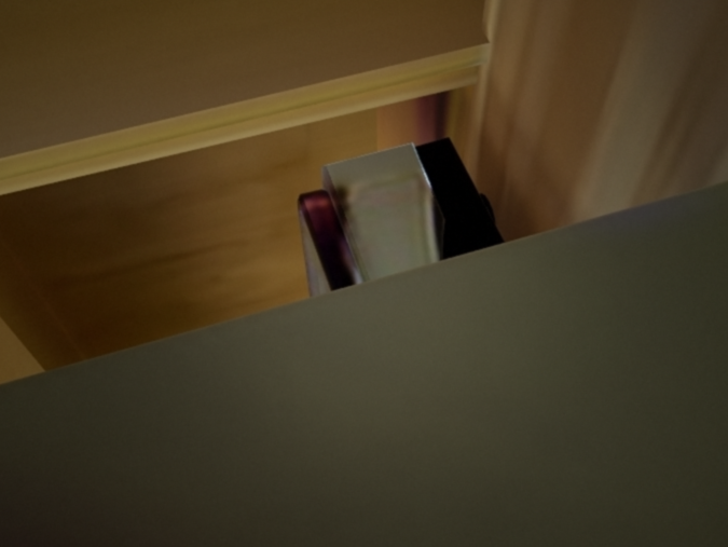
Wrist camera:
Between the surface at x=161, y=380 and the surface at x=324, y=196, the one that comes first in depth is the surface at x=161, y=380.
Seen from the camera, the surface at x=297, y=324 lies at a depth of 14.8 cm.
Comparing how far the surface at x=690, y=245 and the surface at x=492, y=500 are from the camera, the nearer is the surface at x=492, y=500.
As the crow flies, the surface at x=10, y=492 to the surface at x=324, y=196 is 34.6 cm.
